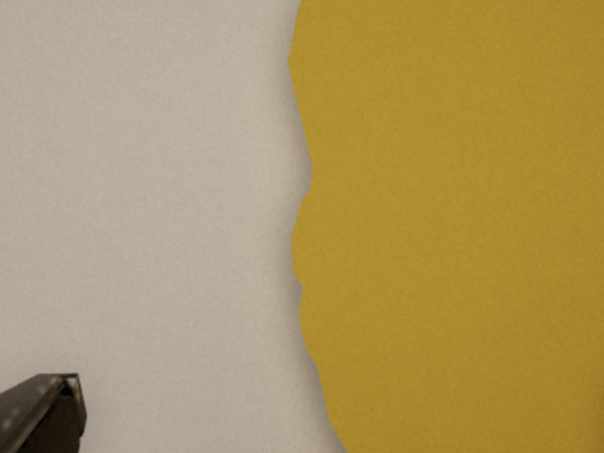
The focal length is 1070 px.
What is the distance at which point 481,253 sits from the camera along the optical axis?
12.8cm

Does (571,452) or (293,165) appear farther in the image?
(293,165)

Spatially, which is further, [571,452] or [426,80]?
[426,80]

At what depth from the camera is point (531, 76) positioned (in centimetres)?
14.1

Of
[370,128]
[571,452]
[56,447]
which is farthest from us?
[370,128]

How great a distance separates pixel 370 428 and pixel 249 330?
2.1cm

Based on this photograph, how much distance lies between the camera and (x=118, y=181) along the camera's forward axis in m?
0.140

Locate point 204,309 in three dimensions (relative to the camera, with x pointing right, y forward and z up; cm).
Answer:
(-1.2, 13.1, -1.0)

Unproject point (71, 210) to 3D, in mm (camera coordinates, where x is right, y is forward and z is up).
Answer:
(-30, 138, 2)

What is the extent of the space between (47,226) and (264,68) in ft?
0.122

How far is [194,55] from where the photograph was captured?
15.0cm

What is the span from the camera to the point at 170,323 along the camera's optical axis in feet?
0.429

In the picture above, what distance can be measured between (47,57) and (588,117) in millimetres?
74

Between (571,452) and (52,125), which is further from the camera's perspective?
(52,125)

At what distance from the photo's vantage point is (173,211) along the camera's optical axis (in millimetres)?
138

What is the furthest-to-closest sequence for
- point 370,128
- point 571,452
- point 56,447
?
1. point 370,128
2. point 571,452
3. point 56,447

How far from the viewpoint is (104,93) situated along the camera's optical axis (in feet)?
0.482

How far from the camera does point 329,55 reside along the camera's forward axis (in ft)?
0.468

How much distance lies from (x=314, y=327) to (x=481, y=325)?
0.064 ft

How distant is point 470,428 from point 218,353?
31mm

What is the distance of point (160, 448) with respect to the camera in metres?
0.123

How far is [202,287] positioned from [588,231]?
4.8cm

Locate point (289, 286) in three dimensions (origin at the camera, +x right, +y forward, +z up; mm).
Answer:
(-2, 133, -7)
